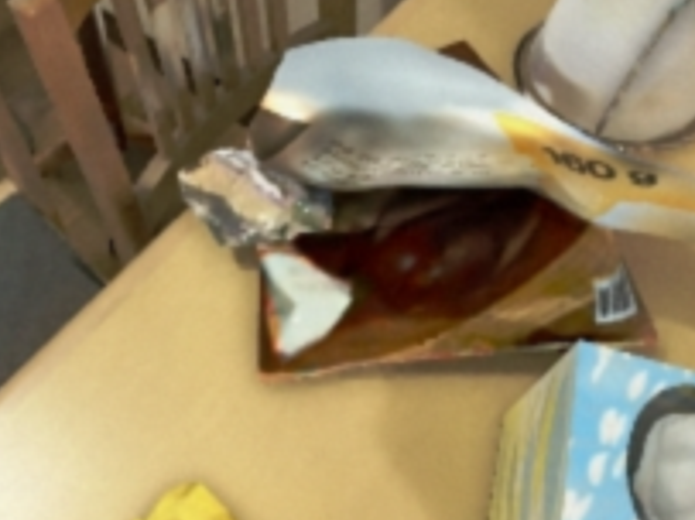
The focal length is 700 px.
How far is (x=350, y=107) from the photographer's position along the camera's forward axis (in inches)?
18.88

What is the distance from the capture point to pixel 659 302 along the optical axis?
0.577 meters

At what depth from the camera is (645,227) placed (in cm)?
46.7

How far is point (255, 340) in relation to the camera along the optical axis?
0.515 meters

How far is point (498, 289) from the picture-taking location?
48.9 cm

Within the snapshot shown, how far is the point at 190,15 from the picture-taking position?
750 millimetres

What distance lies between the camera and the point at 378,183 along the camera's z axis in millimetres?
455

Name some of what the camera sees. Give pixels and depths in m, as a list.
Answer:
- food package (388, 128): 0.466 m

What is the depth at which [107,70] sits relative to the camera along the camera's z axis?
115.2 cm
